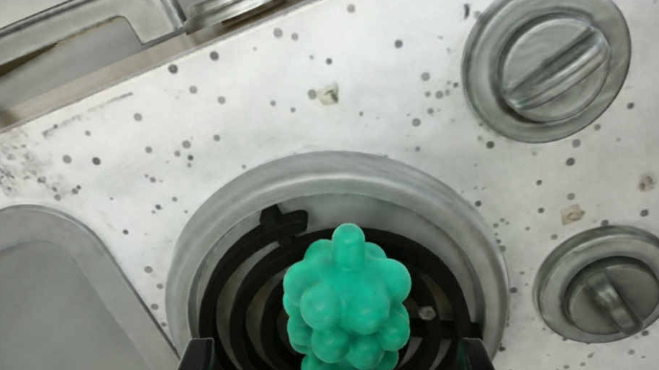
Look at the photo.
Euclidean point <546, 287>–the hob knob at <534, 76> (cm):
8.8
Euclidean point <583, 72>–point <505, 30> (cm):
2.7
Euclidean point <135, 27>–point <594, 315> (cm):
26.4
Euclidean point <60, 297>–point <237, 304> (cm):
15.3
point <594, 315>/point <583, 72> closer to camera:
point <583, 72>
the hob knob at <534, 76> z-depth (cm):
19.1
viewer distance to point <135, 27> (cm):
33.2
